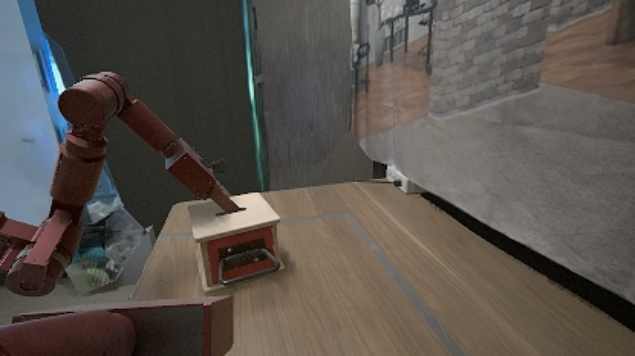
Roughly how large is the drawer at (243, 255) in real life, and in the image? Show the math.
True span ≈ 11.4 cm
Edge pixels: (209, 264), (273, 249)
Span in pixels = √((273 - 209)² + (264 - 249)²) = 66 px
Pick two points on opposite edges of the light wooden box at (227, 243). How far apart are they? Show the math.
True span ≈ 13.8 cm
Edge pixels: (197, 250), (276, 234)
Span in pixels = √((276 - 197)² + (250 - 234)²) = 81 px
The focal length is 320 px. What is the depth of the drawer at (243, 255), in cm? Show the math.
Distance = focal length · true span / span in pixels = 320 · 11.4 / 66 = 55.3 cm
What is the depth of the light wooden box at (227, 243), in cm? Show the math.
Distance = focal length · true span / span in pixels = 320 · 13.8 / 81 = 54.5 cm
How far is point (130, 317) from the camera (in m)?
0.23
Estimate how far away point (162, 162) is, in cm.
200.8
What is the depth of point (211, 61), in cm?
189.5
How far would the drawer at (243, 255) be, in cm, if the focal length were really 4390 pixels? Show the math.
Distance = focal length · true span / span in pixels = 4390 · 11.4 / 66 = 758.3 cm
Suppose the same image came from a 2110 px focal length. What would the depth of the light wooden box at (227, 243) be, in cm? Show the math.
Distance = focal length · true span / span in pixels = 2110 · 13.8 / 81 = 359.5 cm
